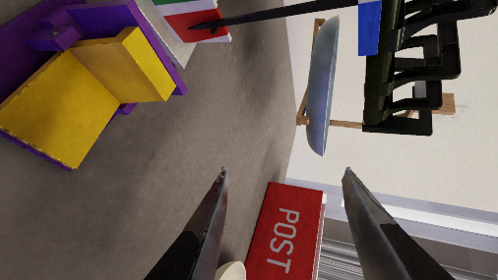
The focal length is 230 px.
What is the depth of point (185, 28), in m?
0.194
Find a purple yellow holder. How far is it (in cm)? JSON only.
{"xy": [100, 68], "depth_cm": 12.3}
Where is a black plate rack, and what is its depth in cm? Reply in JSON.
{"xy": [445, 65], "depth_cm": 20.3}
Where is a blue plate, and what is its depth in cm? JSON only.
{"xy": [320, 113], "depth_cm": 25.3}
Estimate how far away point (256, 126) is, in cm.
47.3
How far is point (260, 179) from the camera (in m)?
0.538
